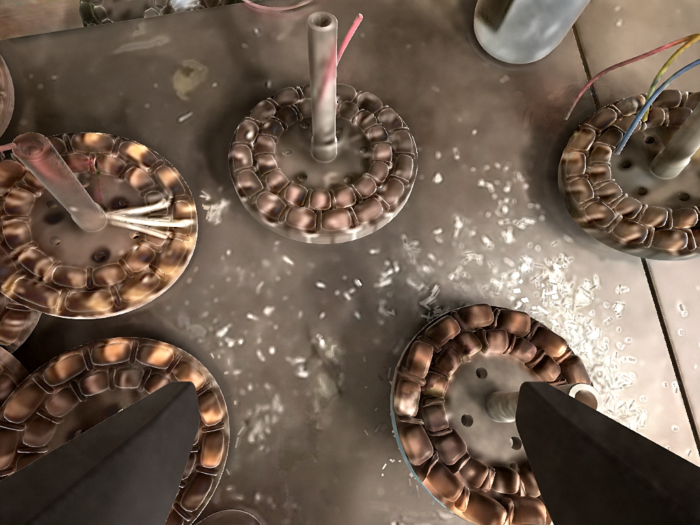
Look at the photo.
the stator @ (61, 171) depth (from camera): 7.8 inches.
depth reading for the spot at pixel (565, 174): 11.4 inches.
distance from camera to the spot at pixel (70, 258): 10.2 inches.
